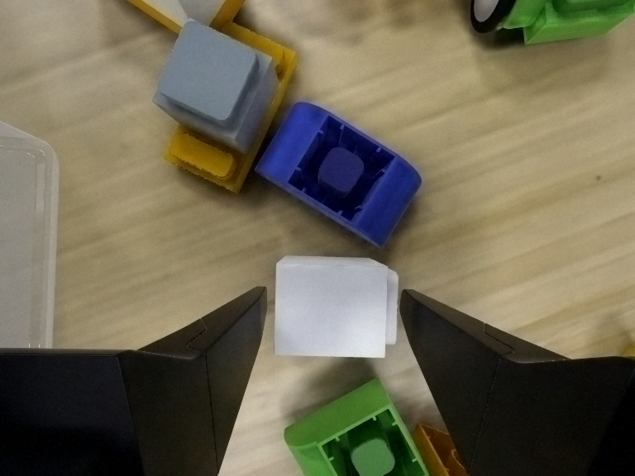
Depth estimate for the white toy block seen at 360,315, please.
92 millimetres
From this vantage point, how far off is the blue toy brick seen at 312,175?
117 millimetres
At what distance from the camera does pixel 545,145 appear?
125 millimetres
